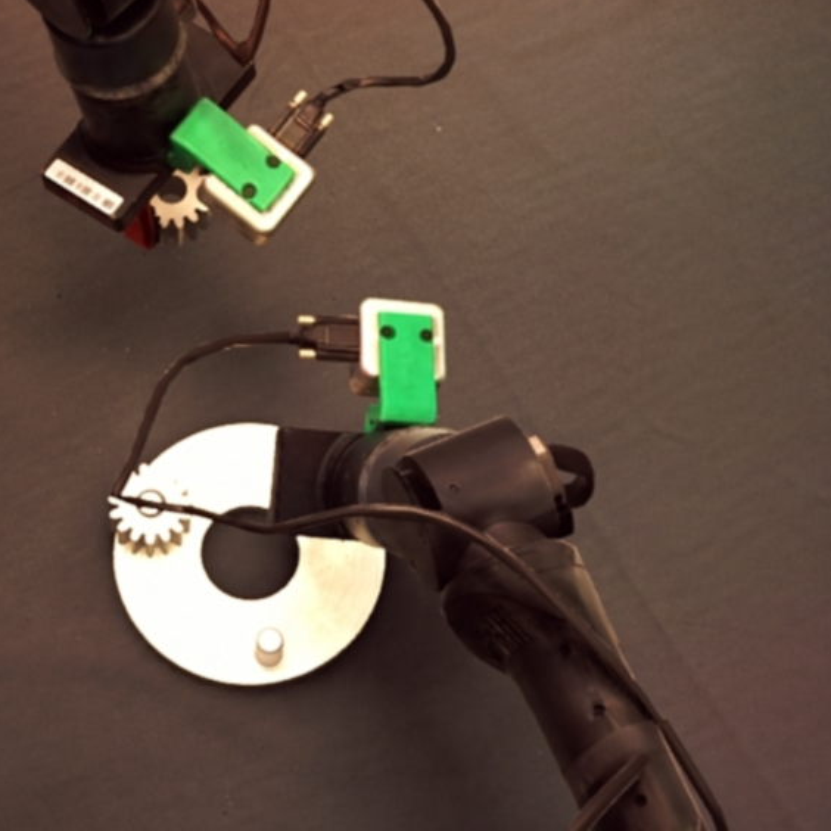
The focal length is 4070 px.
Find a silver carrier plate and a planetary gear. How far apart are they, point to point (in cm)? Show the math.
Silver carrier plate: at (179, 604), depth ≈ 204.9 cm
Planetary gear: at (168, 525), depth ≈ 203.6 cm
Gap across the image ≈ 4.1 cm
Depth gap = 204.9 − 203.6 = 1.3 cm
Straight-line distance = √(gap across the image² + depth gap²) = √(4.1² + 1.3²) = 4.3 cm
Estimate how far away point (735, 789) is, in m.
2.047
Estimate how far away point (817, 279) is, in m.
2.139
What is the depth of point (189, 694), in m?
2.043
